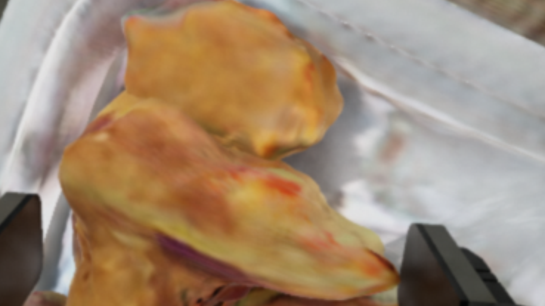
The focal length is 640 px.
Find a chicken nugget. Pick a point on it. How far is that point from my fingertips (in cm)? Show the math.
Where the fingertips would meet: at (223, 234), depth ≈ 15.6 cm
Chicken nugget: at (222, 86), depth ≈ 14.3 cm
Forward = object depth - fingertip depth = 14.3 - 15.6 = -1.3 cm
Right of the fingertips ≈ 0.0 cm
Down from the fingertips ≈ -3.4 cm
Total distance = √(forward² + right² + down²) = √((-1.3)² + 0.0² + (-3.4)²) = 3.6 cm
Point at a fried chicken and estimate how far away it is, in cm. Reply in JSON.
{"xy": [177, 215], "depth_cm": 13.3}
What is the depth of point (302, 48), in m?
0.145
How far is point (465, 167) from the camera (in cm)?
18.6
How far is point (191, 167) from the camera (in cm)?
13.4
